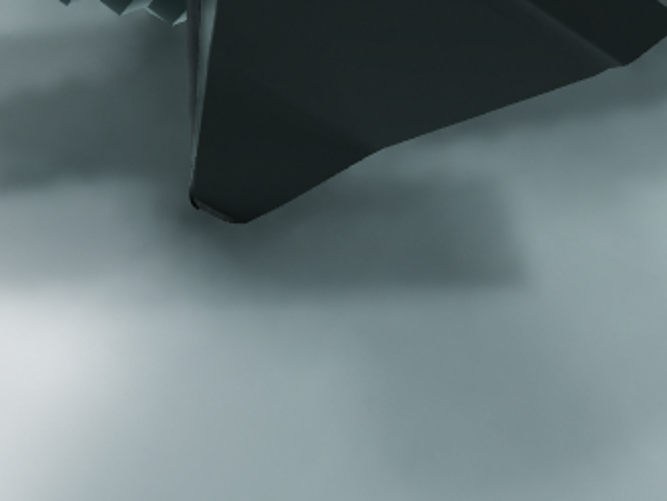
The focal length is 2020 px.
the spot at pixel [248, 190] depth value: 31.4 centimetres
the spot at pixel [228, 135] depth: 30.1 centimetres
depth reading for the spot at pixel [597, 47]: 27.4 centimetres
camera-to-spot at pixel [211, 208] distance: 31.8 centimetres
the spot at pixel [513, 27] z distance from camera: 27.1 centimetres
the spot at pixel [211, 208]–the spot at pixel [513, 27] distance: 6.8 centimetres
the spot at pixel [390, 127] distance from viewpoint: 30.0 centimetres
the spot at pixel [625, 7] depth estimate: 26.9 centimetres
